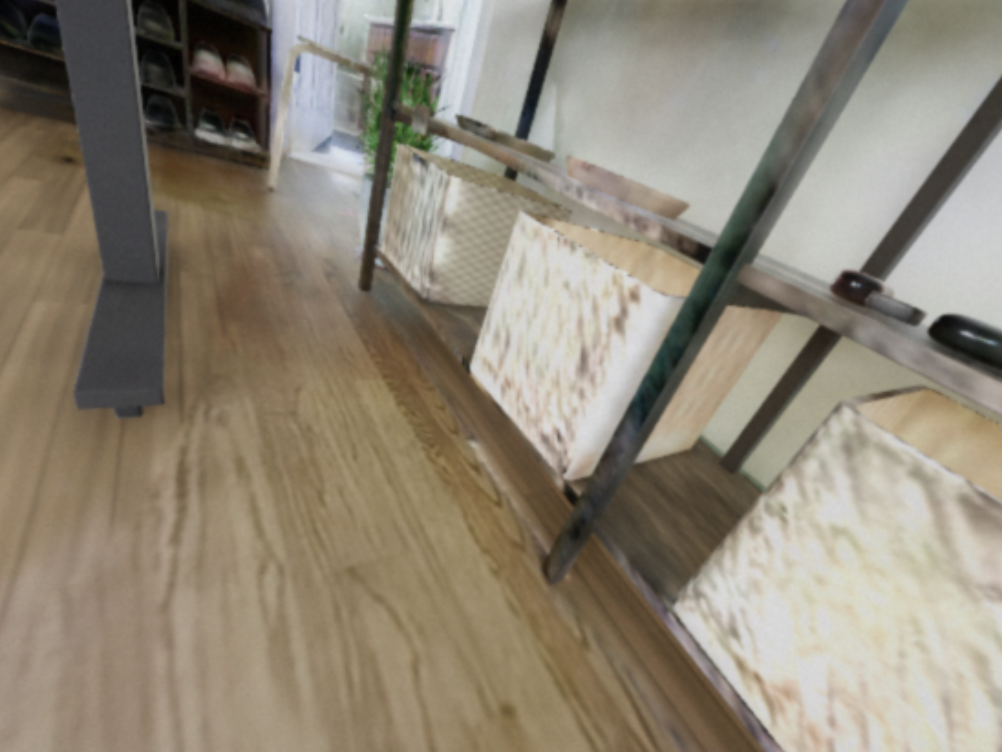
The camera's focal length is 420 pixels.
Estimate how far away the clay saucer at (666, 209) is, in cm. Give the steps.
Real span ≈ 16.1 cm
Edges: (567, 165), (681, 212)
Span in pixels = √((681 − 567)² + (212 − 165)²) = 123 px
Distance = focal length × real span ÷ span in pixels = 420 × 16.1 ÷ 123 = 55.0 cm
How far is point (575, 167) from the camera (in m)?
0.537
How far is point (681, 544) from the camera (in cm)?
49.2
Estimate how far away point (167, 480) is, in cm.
47.6
